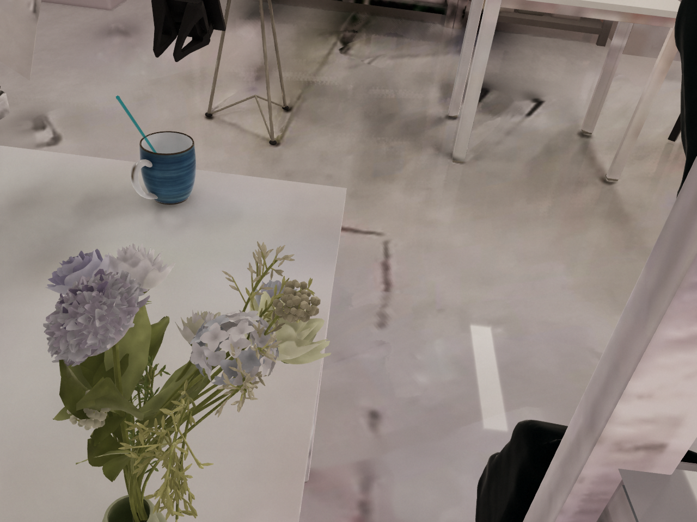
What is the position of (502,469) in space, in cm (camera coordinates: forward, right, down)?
(47.1, 11.6, 15.7)

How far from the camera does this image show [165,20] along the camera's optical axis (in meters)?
0.895

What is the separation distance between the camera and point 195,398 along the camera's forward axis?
365mm

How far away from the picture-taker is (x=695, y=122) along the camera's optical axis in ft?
0.907

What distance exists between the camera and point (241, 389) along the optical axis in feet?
1.007

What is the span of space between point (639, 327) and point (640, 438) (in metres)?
0.063

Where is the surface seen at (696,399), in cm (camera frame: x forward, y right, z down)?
(28.3, 15.7, 6.3)

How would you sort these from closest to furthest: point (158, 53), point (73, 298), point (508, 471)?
point (73, 298), point (508, 471), point (158, 53)

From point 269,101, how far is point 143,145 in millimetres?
1893

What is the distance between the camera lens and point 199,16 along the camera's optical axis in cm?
87.8

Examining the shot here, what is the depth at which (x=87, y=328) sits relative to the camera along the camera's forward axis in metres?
0.334

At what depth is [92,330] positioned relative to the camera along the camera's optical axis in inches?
13.07

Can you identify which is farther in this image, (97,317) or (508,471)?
(508,471)

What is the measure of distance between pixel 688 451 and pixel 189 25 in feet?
2.582

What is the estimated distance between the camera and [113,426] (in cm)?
38.2

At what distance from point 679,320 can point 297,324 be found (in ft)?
0.688

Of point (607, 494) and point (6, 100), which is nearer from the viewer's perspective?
point (607, 494)
